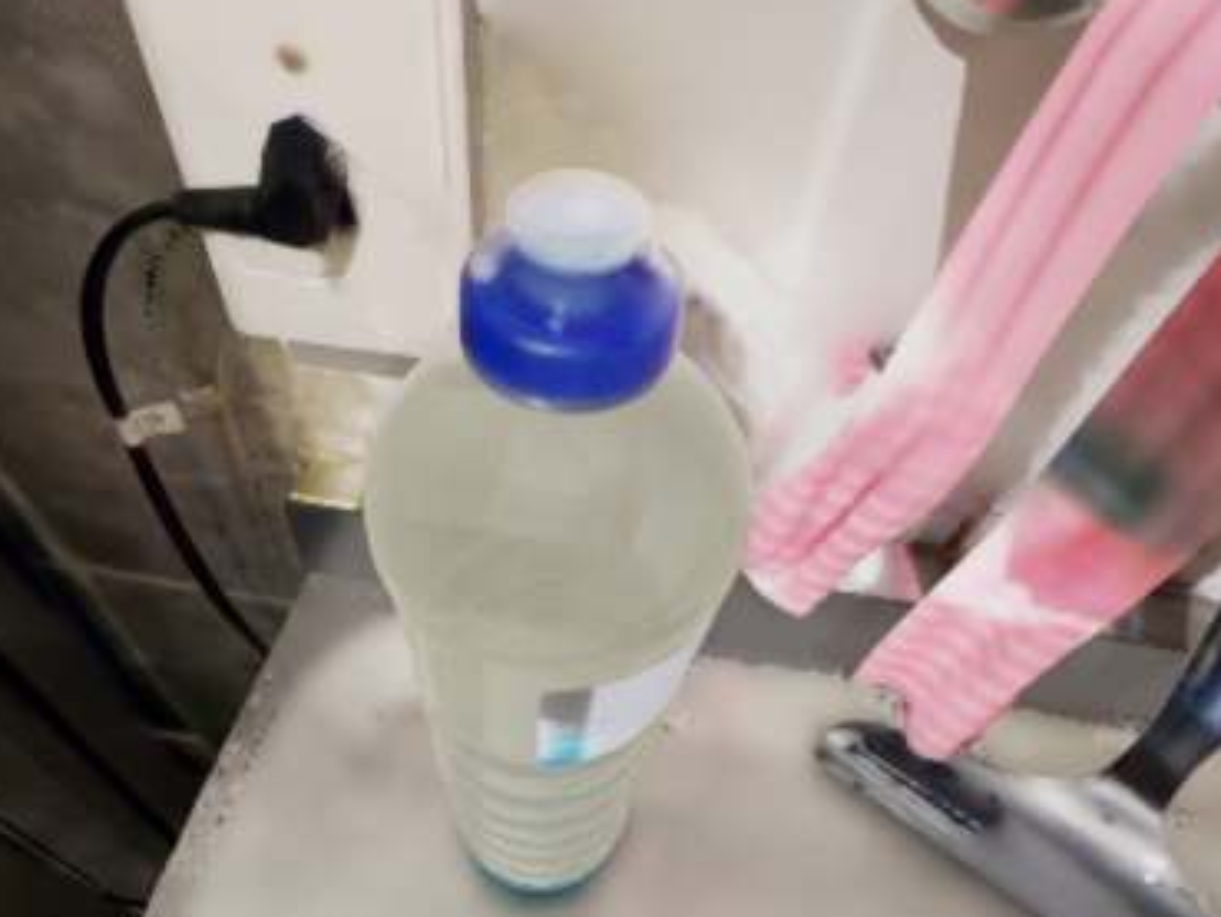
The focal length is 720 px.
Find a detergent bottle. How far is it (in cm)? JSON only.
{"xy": [633, 554], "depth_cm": 8.7}
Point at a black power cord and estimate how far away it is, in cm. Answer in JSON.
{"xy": [246, 220], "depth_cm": 17.1}
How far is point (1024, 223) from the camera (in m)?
0.092
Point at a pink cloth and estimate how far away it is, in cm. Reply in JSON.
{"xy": [845, 494], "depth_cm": 13.2}
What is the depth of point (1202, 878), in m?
0.233
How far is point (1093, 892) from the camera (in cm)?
21.0
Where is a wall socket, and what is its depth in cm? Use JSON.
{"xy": [279, 77], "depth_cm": 16.4}
